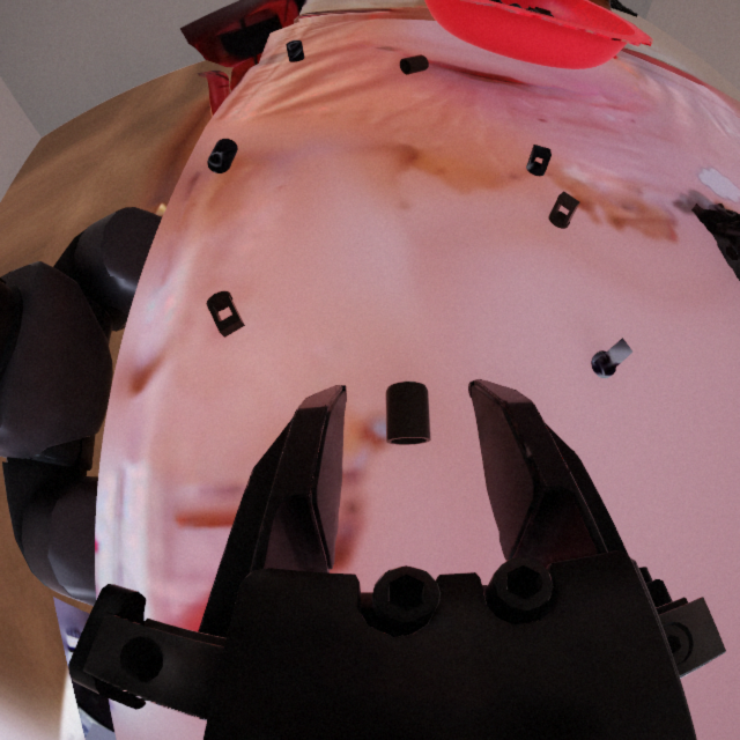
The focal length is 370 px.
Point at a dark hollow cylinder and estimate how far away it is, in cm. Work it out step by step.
Location: (404, 426)
Endpoints: (386, 413), (429, 412)
Size in pixels = √((429 − 386)² + (413 − 412)²) = 43 px
Physical size ≈ 1.4 cm
Depth = focal length × physical size ÷ size in pixels = 370 × 1.4 ÷ 43 = 12.0 cm
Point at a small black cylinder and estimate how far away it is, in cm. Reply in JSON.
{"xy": [228, 150], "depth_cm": 18.0}
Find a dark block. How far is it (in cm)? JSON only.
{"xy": [237, 323], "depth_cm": 14.2}
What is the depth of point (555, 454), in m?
0.06
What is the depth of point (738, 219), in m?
0.15
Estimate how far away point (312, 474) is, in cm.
6.1
